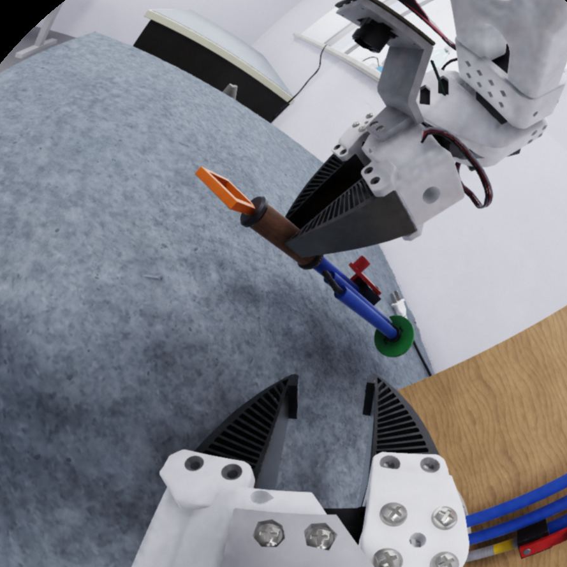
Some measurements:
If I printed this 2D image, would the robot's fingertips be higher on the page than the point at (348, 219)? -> no
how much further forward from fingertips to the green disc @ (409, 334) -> roughly 9.9 cm
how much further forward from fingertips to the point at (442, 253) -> roughly 35.3 cm
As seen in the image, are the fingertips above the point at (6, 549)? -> yes
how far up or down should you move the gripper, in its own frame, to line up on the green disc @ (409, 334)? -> 2.2 cm down
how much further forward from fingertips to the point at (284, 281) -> roughly 11.7 cm
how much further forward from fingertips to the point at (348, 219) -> roughly 3.7 cm
